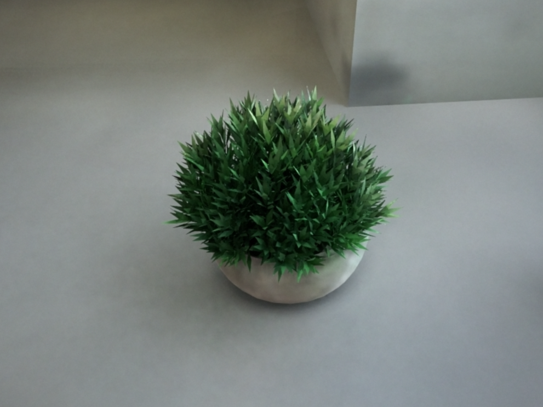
<question>Distance of the green plant located at 258,221 from the lens? I need it in centimetres. Format: JSON</question>
<answer>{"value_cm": 34}</answer>
<question>Which is further into the scene, the spot at 67,215 or the spot at 463,370? Format: JSON</question>
<answer>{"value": "spot at 67,215"}</answer>
<question>What is the depth value of the spot at 94,330? I need it in centimetres. Format: JSON</question>
<answer>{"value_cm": 40}</answer>
<question>which one closer to camera, the spot at 530,272 or the spot at 56,157? Format: JSON</question>
<answer>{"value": "spot at 530,272"}</answer>
